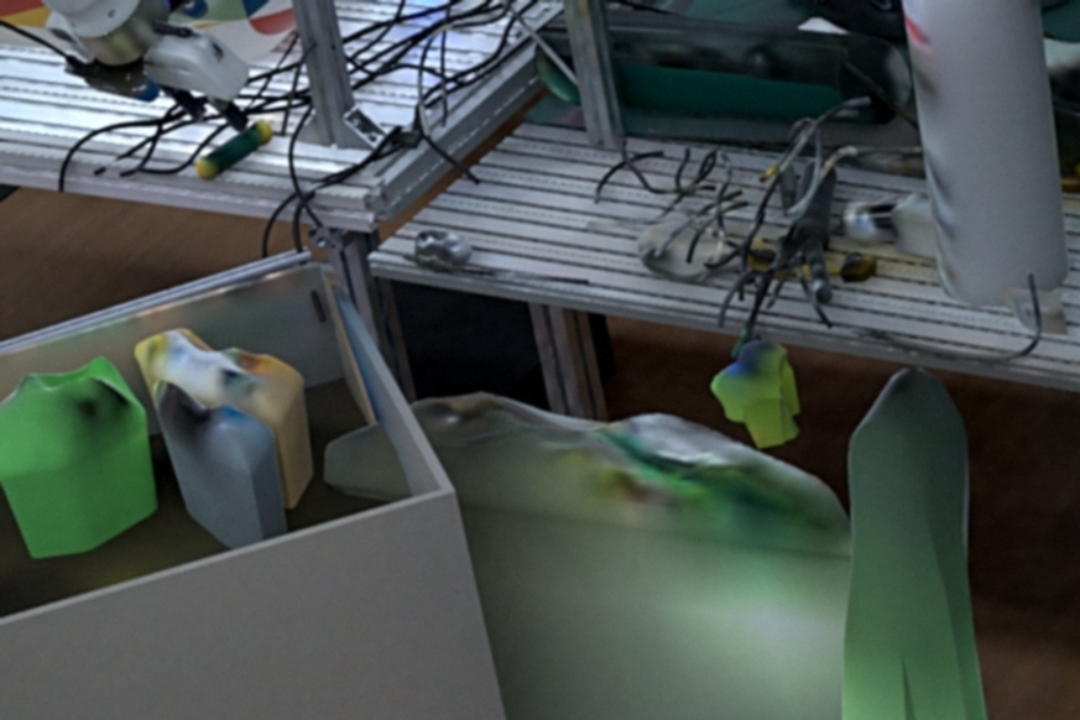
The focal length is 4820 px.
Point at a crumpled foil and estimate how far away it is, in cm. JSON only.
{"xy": [450, 244], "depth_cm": 457.9}
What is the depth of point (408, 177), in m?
4.694
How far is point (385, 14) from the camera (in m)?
4.999
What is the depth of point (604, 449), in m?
4.408
